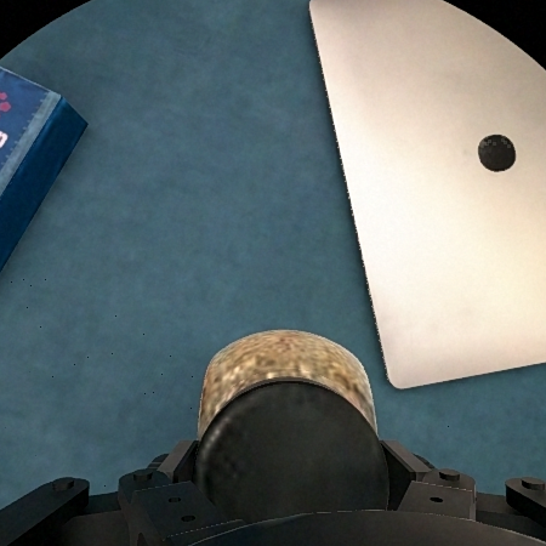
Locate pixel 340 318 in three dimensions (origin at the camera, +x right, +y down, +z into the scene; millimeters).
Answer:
(49, 33, 296)

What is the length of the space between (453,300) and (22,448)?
319 millimetres

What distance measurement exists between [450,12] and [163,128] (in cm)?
23.7

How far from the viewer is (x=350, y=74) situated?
310mm

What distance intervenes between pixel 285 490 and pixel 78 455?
21.1cm

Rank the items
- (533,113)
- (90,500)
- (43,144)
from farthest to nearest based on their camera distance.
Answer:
(533,113)
(43,144)
(90,500)

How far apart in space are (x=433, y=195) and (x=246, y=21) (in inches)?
7.91

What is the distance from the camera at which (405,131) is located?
304 millimetres

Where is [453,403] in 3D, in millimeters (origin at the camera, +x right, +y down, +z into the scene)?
(129, 93, 290)

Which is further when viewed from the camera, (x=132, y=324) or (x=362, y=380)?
(x=132, y=324)

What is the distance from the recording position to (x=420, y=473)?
113 mm

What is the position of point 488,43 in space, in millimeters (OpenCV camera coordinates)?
(163, -174, 314)

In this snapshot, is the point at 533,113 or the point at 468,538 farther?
the point at 533,113

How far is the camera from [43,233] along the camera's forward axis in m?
0.299

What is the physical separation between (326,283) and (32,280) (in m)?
0.216

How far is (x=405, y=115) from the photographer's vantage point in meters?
0.305

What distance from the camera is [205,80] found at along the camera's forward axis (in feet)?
1.046

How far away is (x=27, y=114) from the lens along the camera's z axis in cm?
27.3

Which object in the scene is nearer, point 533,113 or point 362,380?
point 362,380

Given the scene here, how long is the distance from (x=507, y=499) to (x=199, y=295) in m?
0.229

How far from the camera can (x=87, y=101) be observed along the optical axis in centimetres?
31.4

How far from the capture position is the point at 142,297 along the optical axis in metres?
0.294

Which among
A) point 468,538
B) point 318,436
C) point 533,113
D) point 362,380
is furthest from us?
point 533,113
